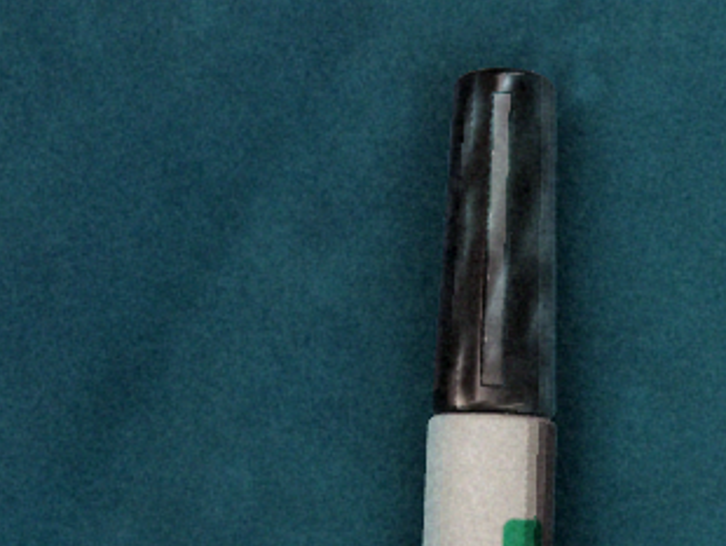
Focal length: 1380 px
- Need depth of the spot at pixel [717, 512] from the camera. Use mm. Leave out the unit.
= 177
- Check whether the distance from the camera to the spot at pixel [481, 526] is below 350 mm. True or false?
= True.
- How far is the spot at pixel [36, 130] from me, looking through this camera in mm? Leave out the unit.
= 193
